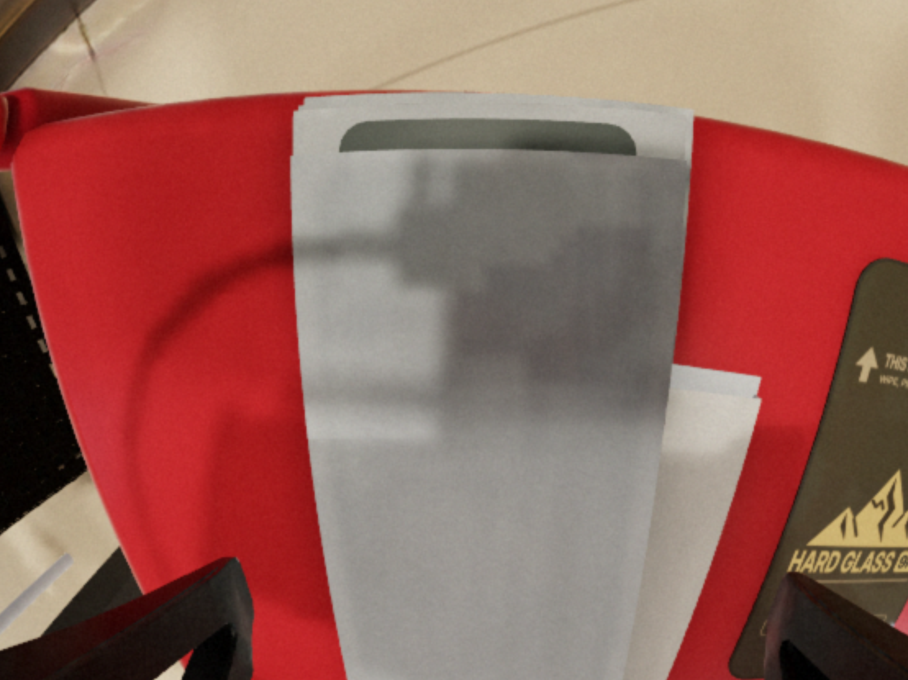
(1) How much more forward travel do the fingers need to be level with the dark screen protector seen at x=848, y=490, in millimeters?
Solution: 61 millimeters
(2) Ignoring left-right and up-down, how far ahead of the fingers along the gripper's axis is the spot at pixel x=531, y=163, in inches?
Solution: 2.0 inches
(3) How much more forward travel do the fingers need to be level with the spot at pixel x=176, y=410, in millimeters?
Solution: 59 millimeters
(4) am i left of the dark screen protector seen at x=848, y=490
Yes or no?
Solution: Yes
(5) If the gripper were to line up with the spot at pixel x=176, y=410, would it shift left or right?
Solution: Left
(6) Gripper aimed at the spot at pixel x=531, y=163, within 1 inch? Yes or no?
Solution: No
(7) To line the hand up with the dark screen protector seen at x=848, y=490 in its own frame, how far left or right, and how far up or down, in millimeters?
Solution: Right: 101 millimeters, down: 19 millimeters
